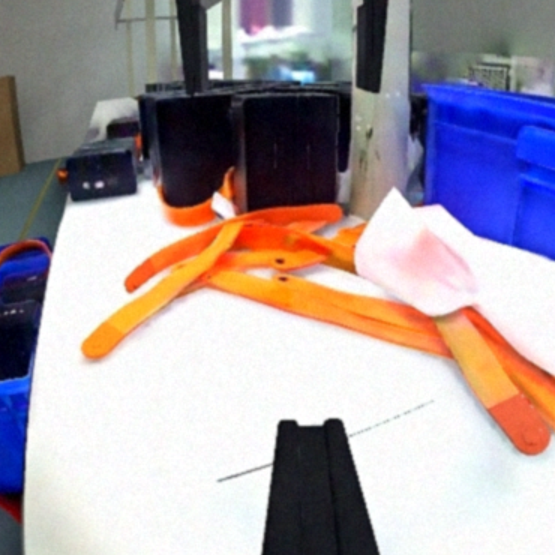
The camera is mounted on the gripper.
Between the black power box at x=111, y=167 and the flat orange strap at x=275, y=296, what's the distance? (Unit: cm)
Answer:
39.2 centimetres.
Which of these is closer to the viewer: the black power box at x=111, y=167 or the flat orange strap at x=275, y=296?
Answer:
The flat orange strap.
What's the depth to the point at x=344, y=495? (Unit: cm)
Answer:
6.6 centimetres.
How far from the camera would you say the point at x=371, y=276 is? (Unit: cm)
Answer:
31.2 centimetres.
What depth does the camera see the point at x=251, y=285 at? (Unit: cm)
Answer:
34.0 centimetres.
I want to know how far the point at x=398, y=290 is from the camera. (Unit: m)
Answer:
0.292 metres.
